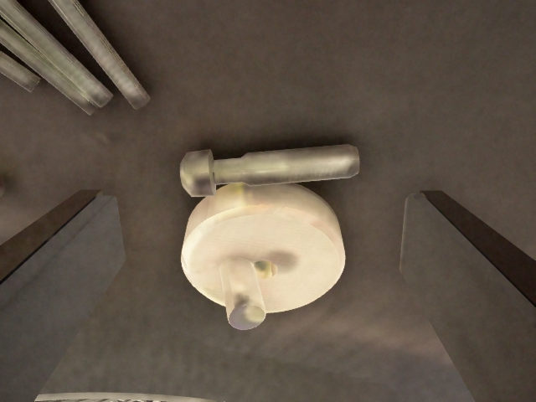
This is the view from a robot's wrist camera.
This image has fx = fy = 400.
<question>The distance from the gripper fingertips to the cream disc @ [250, 264] is what? Round it.</question>
<answer>Approximately 2 cm</answer>
<question>Measured only along the gripper's pointing direction, how far away from the fingertips is the thick metal bolt @ [203, 180]? Round it.</question>
<answer>Approximately 1 cm</answer>
<question>Measure the sideways offset of the long screw @ [84, 79] from the jaws. Round it.</question>
<answer>Left: 3 cm</answer>
<question>Say how far the tool tip is from the spot at [460, 198]. Round it.</question>
<answer>Approximately 6 cm</answer>
<question>Sideways move to line up with the spot at [410, 110], please. Round it.</question>
<answer>Right: 3 cm</answer>
<question>Guess how far the spot at [203, 394] is from the lens. Round it.</question>
<answer>Approximately 18 cm</answer>
